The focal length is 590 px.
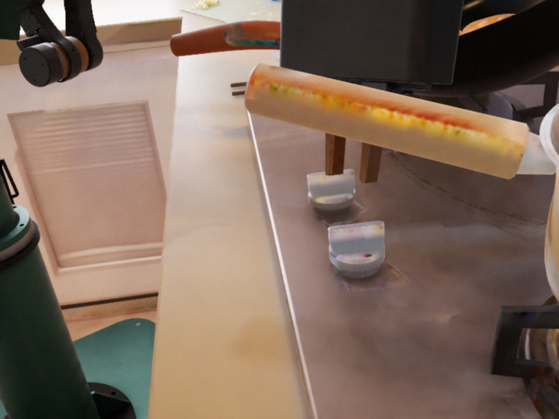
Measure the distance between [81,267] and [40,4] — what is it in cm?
79.9

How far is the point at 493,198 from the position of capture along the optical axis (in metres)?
0.519

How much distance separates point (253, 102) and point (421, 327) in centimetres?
18.4

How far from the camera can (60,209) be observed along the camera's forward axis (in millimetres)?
1508

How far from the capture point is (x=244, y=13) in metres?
1.212

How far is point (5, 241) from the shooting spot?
2.570ft

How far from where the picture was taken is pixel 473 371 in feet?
1.160

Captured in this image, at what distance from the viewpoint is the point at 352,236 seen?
0.435 meters

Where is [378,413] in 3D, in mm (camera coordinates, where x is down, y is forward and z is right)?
(115, 333, 56)

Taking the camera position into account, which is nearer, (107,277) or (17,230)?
(17,230)

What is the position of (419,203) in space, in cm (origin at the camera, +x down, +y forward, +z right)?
(-0.5, 52.3, 12.4)

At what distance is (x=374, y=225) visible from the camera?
17.07 inches

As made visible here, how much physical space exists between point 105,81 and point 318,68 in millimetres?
1033

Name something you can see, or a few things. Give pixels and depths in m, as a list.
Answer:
- stove knob (351, 248): 0.437 m
- milk pan (474, 138): 0.301 m

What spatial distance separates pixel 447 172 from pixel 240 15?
0.776m

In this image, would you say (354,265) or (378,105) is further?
(354,265)

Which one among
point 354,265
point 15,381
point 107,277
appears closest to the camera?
point 354,265

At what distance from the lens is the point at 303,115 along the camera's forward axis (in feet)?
1.077
